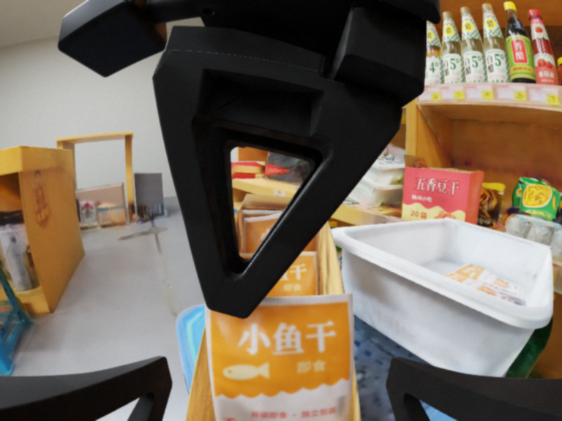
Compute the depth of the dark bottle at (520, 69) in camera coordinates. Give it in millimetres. Maybe 303 mm.
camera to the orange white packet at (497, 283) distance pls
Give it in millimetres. The camera is 271 mm from the orange white packet at (497, 283).
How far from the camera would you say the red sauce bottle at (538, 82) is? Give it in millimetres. 279 mm or so.
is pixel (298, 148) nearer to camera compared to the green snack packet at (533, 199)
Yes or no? yes
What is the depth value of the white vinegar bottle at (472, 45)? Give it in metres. Around 0.385 m.
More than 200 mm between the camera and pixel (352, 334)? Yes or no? no
